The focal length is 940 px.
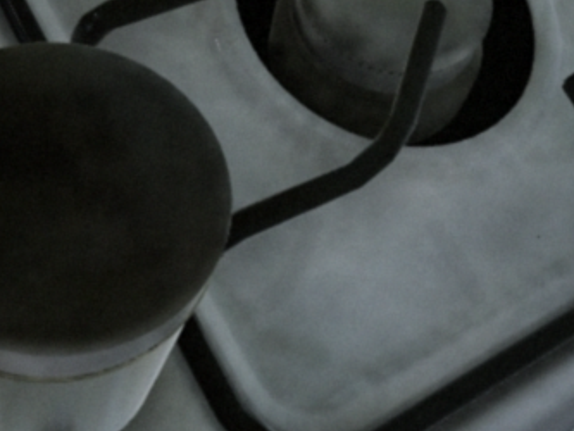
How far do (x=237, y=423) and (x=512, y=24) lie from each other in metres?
0.235

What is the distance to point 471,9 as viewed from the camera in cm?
28.0

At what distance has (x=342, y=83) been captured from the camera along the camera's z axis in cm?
28.1

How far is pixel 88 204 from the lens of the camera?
0.125m

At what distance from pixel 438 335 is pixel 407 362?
13mm

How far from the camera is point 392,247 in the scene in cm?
26.5

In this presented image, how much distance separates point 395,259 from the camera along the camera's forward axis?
26.4 centimetres

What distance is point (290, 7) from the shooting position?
0.292 m

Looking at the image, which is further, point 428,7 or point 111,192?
point 428,7

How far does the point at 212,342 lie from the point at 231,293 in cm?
2.3

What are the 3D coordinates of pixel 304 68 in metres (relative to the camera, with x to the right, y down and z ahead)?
(0.005, -0.045, 0.285)

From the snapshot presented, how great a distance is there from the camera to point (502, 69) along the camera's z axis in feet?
1.211

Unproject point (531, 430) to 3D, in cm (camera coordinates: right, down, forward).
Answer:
(6.0, 5.2, 22.6)

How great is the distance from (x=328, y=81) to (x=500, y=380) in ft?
0.345

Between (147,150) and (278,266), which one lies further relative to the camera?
(278,266)

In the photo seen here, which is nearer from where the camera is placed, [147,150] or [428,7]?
[147,150]

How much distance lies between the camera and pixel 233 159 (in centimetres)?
26.4
